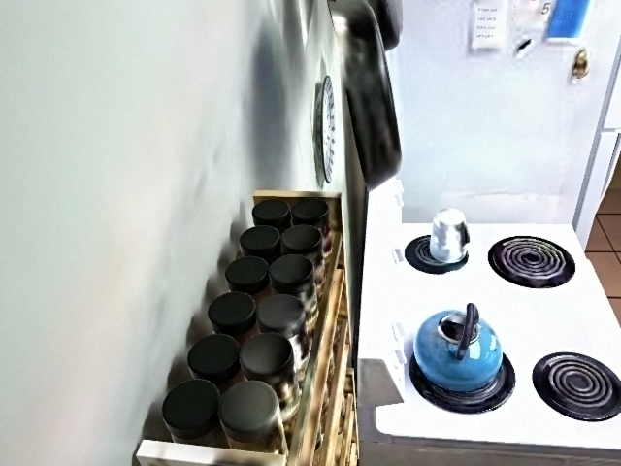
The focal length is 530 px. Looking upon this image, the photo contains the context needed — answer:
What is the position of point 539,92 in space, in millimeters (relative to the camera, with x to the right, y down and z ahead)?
(700, -429, 1613)

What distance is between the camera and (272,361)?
15.24 inches

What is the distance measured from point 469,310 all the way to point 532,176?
0.873 metres

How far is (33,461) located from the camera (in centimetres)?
25.0

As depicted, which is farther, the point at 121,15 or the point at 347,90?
the point at 347,90

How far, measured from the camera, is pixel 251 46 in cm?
63.9

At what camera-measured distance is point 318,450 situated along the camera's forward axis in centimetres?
54.2

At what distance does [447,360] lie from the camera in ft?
3.750

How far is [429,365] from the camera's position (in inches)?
46.00

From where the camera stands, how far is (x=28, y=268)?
24.6 cm

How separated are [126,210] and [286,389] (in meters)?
0.177

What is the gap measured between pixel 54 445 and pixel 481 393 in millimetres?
1083

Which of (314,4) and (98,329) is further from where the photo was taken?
(314,4)

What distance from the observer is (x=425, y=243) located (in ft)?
5.288

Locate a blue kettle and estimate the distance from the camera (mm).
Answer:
(441, 354), 1153 mm

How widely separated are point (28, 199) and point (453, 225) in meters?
1.322

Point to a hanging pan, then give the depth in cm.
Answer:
(374, 109), 58.7 cm

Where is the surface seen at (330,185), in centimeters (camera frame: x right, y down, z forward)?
(5.6, -13.1, 147.1)

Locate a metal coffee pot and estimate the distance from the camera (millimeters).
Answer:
(447, 233), 1470 millimeters

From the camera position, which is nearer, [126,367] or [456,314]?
[126,367]
